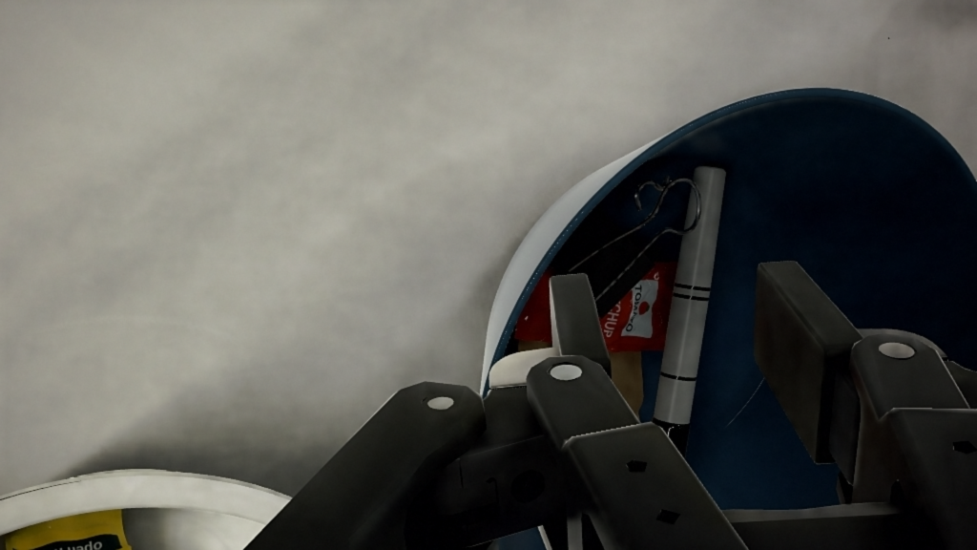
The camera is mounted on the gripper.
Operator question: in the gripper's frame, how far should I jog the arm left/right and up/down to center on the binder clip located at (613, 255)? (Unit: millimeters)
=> Right by 2 millimeters, down by 25 millimeters.
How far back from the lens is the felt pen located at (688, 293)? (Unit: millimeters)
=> 272 millimeters.
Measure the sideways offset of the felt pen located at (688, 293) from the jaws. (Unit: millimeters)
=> Right by 26 millimeters.
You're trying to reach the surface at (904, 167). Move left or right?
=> Right.
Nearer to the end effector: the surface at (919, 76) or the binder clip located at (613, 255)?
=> The binder clip located at (613, 255).
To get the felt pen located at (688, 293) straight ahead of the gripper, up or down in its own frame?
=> Down.
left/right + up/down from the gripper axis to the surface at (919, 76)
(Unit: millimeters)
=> Right by 117 millimeters, up by 20 millimeters.
